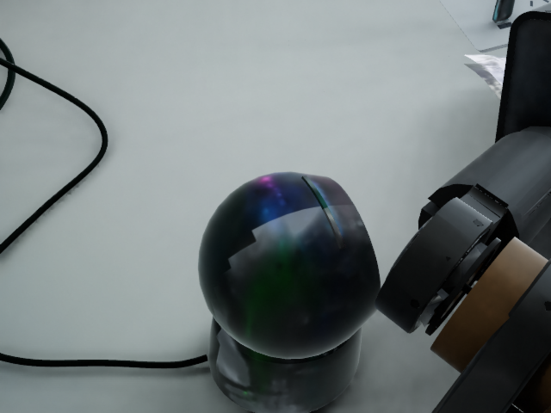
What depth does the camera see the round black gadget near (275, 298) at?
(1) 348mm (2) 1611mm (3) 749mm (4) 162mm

1

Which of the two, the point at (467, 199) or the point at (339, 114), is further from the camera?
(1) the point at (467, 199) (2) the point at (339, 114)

2

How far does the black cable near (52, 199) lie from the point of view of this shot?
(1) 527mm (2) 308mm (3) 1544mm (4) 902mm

1

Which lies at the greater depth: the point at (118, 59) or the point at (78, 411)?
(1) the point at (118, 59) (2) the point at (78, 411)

1

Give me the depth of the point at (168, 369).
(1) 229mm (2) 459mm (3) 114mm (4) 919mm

2

